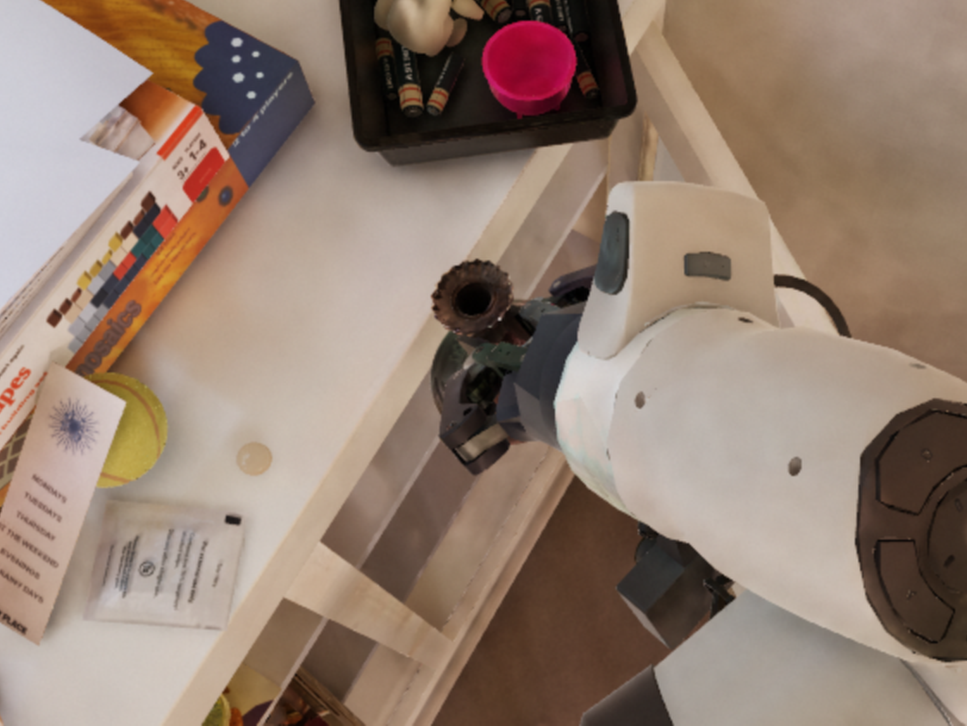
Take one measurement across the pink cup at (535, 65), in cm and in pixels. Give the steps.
Real size: about 5.8 cm
Edge pixels: (486, 78), (575, 56)
Size in the image = sqrt((575 - 486)^2 + (78 - 56)^2) = 92 px
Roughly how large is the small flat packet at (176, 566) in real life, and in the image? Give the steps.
Real size: about 8.0 cm
Edge pixels: (95, 560), (237, 572)
Size in the image = sqrt((237 - 95)^2 + (572 - 560)^2) = 143 px
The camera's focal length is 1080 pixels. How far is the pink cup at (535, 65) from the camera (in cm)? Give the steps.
Distance = focal length * real size / size in the image = 1080 * 5.8 / 92 = 68.1 cm
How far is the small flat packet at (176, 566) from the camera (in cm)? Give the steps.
Distance = focal length * real size / size in the image = 1080 * 8.0 / 143 = 60.4 cm
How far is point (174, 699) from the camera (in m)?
0.58
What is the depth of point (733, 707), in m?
0.34
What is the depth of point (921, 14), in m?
0.78
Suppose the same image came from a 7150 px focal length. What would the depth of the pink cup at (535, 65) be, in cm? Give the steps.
Distance = focal length * real size / size in the image = 7150 * 5.8 / 92 = 450.8 cm
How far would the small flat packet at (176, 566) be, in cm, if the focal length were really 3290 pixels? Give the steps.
Distance = focal length * real size / size in the image = 3290 * 8.0 / 143 = 184.1 cm
